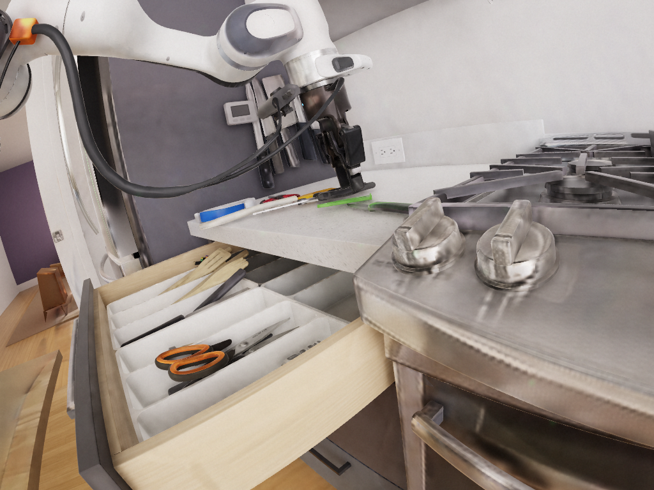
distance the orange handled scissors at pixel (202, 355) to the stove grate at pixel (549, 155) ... 24.4in
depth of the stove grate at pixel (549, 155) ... 18.4in
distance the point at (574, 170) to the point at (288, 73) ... 18.3in
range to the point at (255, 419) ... 9.7in
